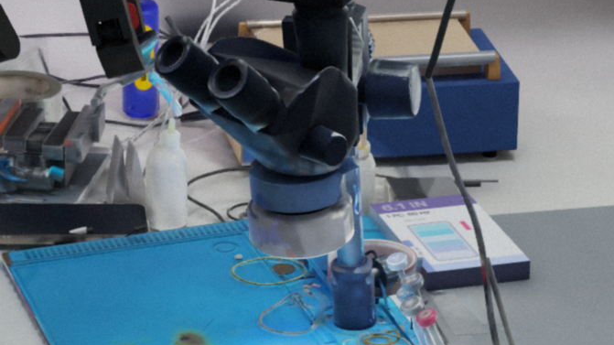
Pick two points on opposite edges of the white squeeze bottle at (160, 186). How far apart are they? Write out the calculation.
Real span ~ 4.1 cm
Edge pixels: (145, 186), (187, 186)
Span in the image = 187 - 145 = 42 px
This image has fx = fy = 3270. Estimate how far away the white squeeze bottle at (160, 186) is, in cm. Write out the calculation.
Distance = focal length * real span / span in the image = 3270 * 4.1 / 42 = 319.2 cm
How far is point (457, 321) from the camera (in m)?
3.025
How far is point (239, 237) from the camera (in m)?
3.195
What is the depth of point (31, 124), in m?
3.330
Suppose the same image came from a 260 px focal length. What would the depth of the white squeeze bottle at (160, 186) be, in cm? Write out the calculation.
Distance = focal length * real span / span in the image = 260 * 4.1 / 42 = 25.4 cm
